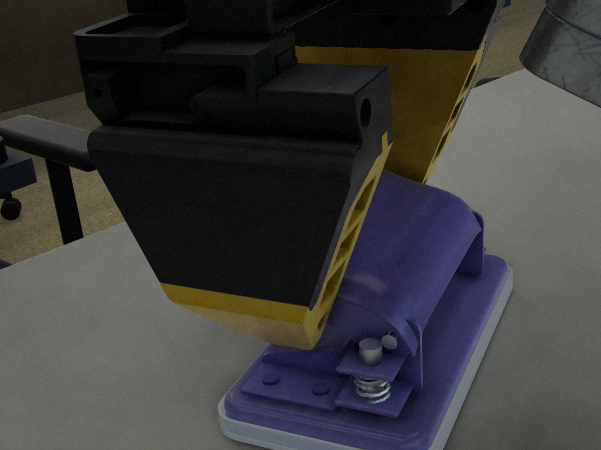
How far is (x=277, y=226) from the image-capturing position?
0.531ft

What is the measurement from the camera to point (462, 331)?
229mm

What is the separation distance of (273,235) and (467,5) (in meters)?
0.108

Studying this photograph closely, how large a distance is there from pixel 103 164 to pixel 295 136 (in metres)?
0.043

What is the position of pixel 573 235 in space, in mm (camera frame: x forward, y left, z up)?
(302, -99, -4)

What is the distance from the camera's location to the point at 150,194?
171 millimetres

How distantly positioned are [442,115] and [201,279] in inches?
4.09

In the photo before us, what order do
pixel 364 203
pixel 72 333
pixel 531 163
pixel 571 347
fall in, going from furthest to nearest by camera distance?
pixel 531 163
pixel 72 333
pixel 571 347
pixel 364 203

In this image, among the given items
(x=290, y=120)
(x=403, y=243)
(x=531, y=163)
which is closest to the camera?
(x=290, y=120)

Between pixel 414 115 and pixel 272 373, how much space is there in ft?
0.297

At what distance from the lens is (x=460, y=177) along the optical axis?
1.191 feet

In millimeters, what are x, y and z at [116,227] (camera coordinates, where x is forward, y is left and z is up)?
(343, 77, -1)

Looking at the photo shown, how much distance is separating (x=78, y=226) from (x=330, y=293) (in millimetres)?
985

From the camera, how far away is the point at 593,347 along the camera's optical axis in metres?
0.236

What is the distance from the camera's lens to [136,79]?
176 mm

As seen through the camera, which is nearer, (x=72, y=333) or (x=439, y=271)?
(x=439, y=271)

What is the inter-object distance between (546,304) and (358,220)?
108 millimetres

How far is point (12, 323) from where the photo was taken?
0.275 meters

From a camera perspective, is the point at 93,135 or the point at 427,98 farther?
the point at 427,98

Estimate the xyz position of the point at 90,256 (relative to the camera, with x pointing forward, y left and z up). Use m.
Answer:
(0.318, 0.081, -0.012)

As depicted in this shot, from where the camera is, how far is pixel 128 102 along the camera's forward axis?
17.6 cm

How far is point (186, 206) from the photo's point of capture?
0.169 metres

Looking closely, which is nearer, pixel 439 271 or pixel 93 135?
pixel 93 135
